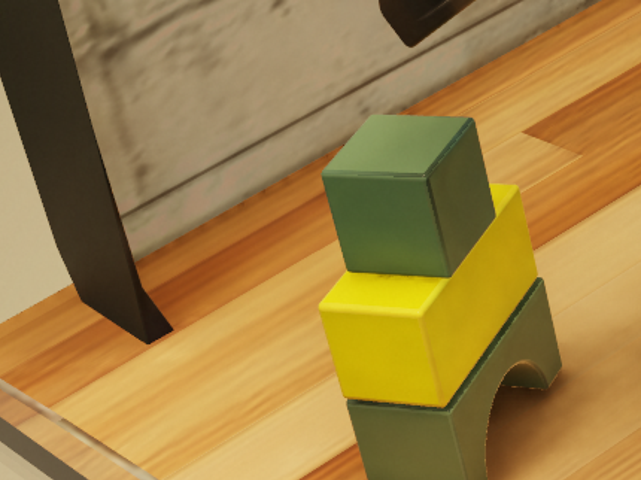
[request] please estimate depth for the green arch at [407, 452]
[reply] Seen from the camera, the green arch at [407, 452] lies at a depth of 588 mm.
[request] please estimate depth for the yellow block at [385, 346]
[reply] Seen from the camera, the yellow block at [385, 346] lies at a depth of 569 mm.
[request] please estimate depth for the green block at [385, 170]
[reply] Seen from the camera, the green block at [385, 170] lies at a depth of 558 mm.
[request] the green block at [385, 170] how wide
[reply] Side to side, the width of the green block at [385, 170] is about 42 mm.
